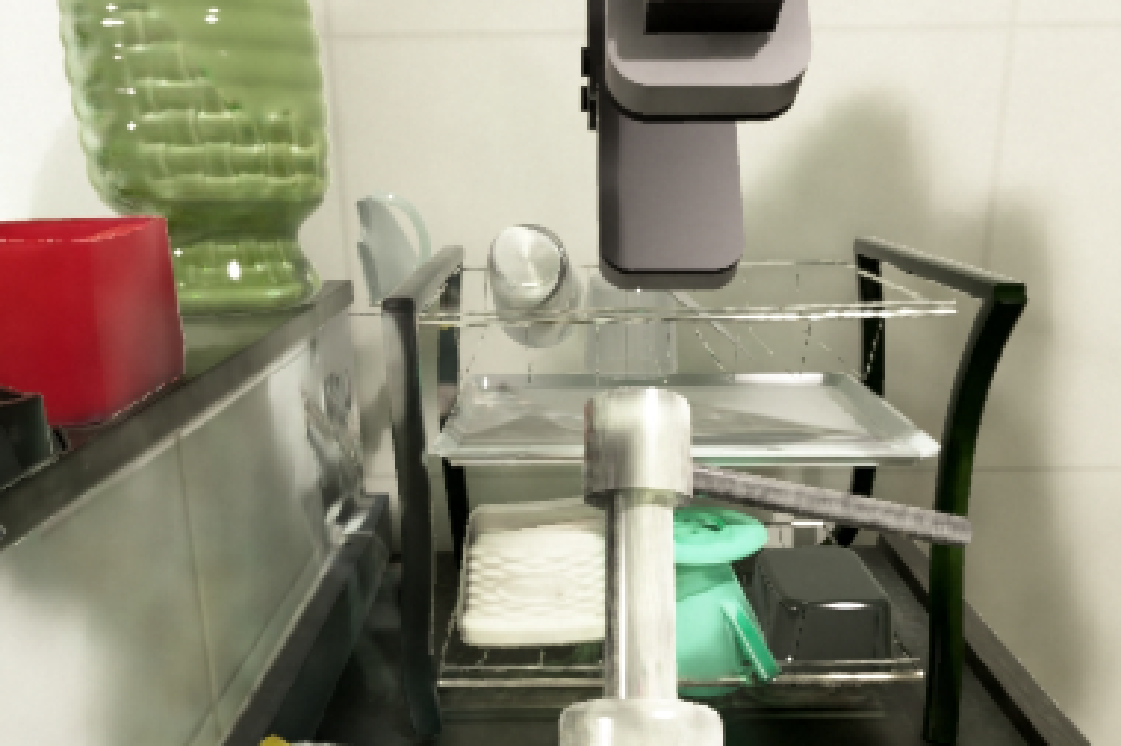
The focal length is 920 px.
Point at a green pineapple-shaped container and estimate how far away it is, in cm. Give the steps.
Position in the image: (181, 42)
Edge pixels: (70, 110), (324, 78)
Apparent size = sqrt((324 - 70)**2 + (110 - 78)**2) = 256 px
Physical size ~ 19.0 cm
Distance = focal length * physical size / apparent size = 920 * 19.0 / 256 = 68.3 cm
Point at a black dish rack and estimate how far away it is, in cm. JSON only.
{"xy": [402, 325], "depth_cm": 58.8}
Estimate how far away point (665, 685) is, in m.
0.10
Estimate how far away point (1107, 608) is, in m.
1.03
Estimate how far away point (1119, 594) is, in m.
1.02
